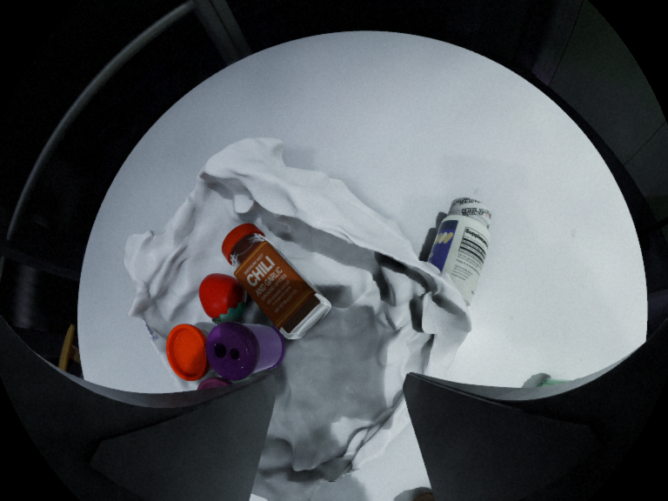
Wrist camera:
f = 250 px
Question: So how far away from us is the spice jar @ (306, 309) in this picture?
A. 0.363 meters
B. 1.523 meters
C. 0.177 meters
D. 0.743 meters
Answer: C. 0.177 meters

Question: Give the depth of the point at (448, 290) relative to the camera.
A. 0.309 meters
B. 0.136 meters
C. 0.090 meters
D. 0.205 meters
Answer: B. 0.136 meters

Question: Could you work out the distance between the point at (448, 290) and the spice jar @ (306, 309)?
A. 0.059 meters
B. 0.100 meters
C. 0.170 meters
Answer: B. 0.100 meters

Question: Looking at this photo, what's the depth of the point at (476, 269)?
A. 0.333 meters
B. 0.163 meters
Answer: B. 0.163 meters

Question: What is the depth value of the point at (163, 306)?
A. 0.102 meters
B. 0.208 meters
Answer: B. 0.208 meters

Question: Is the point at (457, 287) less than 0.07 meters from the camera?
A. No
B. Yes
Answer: A. No

